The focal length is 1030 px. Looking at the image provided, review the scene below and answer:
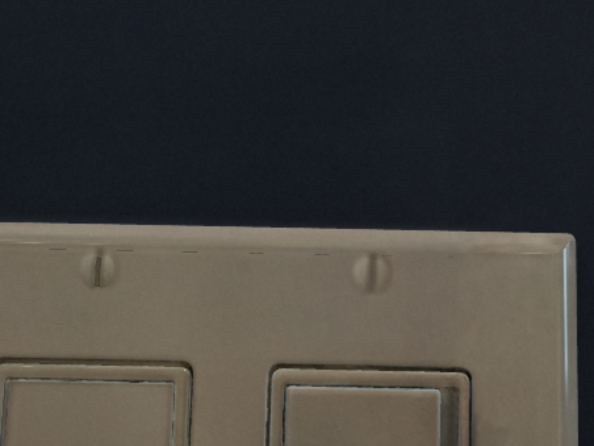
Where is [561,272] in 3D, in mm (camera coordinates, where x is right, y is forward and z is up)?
(44, 169, -8)

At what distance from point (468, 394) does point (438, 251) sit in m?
0.024

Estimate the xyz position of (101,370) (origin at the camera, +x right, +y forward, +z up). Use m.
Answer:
(-0.032, 0.172, -0.024)

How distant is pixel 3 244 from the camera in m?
0.177

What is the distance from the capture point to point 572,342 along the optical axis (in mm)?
170

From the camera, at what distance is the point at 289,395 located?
16.7 cm

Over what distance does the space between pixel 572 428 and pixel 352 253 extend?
0.046 m

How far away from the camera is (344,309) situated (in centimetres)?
17.1

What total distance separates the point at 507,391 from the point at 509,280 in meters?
0.018

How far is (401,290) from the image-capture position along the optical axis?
0.560 feet

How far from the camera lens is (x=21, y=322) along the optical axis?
175 mm

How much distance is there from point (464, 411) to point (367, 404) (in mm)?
16

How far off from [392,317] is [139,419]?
4.5 centimetres

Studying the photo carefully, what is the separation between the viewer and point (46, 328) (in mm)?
174

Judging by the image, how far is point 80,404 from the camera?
171 mm

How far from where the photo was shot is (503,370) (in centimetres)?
16.7

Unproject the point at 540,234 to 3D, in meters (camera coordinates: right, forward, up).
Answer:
(0.042, 0.174, -0.002)

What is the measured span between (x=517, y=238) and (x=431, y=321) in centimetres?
2.1
